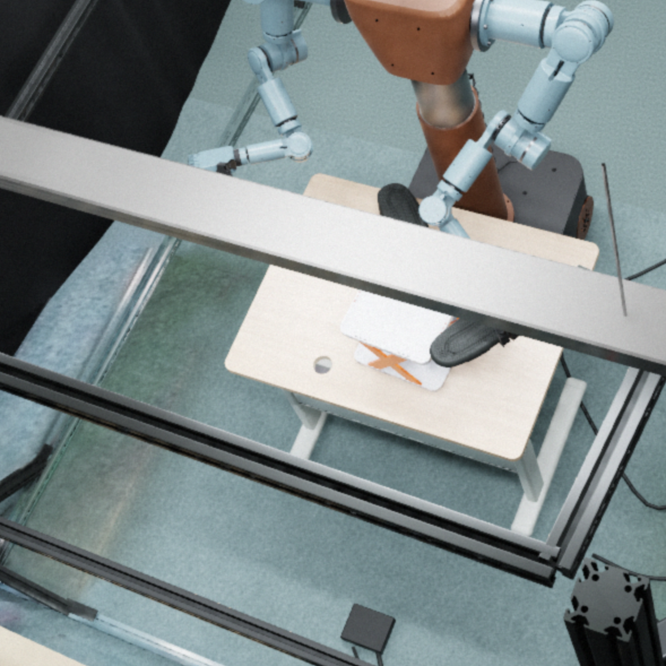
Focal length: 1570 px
What distance separates the spot at column 8, row 546 from the camera? Reply in plain English.
Approximately 4.55m.

What distance separates the spot at column 77, row 352 from the camera? Reply in plain English.
Approximately 4.81m.

What distance separates the spot at column 377, row 112 from the camera? Reply in plain English.
Approximately 4.95m.

What distance separates the spot at column 593, row 62 from the camera? Reply in plain English.
Approximately 4.85m.

What distance separates the spot at column 629, row 53 from the camera? Reply in plain English.
Approximately 4.83m.

